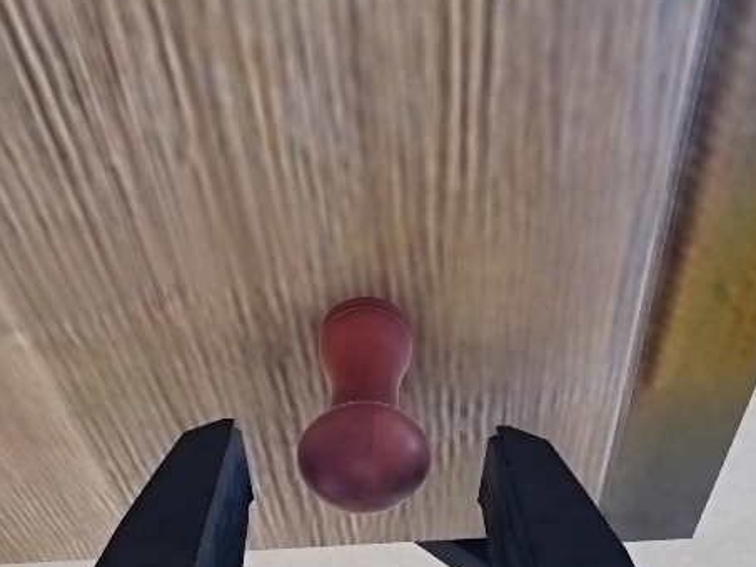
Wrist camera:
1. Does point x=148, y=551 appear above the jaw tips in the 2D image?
No.
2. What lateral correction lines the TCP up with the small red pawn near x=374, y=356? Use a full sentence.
Taken left-right from the claw, the small red pawn near x=374, y=356 is located 0.2cm to the right.
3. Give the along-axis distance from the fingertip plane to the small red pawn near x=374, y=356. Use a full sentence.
Ignoring sideways offset, the small red pawn near x=374, y=356 is ahead of the fingertips along the gripper's pointing direction by 2.5cm.
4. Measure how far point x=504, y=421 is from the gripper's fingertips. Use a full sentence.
The gap between the jaw tips and point x=504, y=421 is about 7.4cm.
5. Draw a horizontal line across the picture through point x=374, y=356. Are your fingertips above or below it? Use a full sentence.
The fingertips appear below point x=374, y=356 in the picture.
